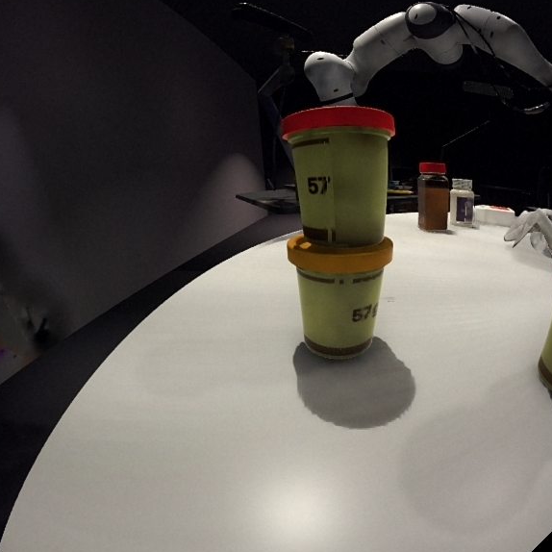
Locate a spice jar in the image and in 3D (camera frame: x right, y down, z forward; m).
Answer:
[431, 211], at (0.240, -0.097, 0.361)

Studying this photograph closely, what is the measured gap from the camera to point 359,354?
12.6 cm

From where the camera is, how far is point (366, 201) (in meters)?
0.098

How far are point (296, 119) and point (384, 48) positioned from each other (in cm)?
70.3

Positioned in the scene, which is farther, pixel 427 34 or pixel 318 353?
pixel 427 34

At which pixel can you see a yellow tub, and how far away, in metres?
(326, 303), 0.115 metres

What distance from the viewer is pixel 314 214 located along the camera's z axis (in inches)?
4.20

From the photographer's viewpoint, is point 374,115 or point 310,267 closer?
point 374,115

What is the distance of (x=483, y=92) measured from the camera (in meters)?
0.524

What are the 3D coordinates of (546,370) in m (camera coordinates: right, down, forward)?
(0.126, 0.045, 0.075)

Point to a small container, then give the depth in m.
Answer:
(464, 205), 0.381 m

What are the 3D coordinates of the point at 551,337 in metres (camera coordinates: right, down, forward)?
(0.126, 0.030, 0.075)

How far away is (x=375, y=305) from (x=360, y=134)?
75 millimetres

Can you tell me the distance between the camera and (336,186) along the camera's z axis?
0.316ft

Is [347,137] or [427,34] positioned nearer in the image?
[347,137]

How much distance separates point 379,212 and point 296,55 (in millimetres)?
891

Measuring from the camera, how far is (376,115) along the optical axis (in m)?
0.083

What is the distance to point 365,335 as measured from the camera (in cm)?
12.3

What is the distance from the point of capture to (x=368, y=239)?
4.13 inches

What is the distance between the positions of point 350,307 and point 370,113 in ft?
0.257
